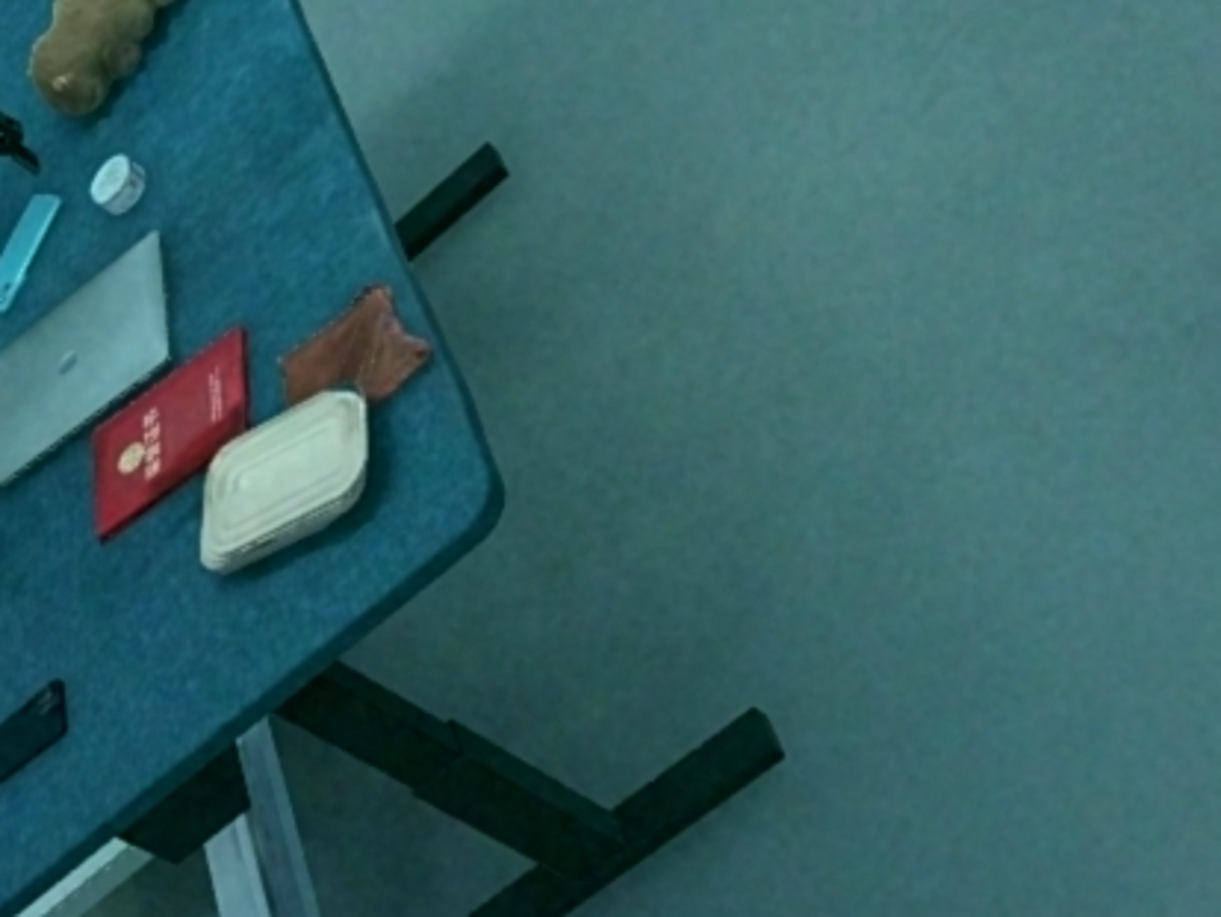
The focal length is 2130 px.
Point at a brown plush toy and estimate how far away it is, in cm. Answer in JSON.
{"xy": [110, 36], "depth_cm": 265.6}
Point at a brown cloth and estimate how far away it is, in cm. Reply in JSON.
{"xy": [358, 340], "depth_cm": 211.8}
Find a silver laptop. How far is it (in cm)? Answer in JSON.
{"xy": [87, 340], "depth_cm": 244.5}
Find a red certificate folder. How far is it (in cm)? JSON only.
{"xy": [178, 414], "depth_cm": 226.5}
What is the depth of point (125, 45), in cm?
266.4
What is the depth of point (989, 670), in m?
2.351
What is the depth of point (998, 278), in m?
2.587
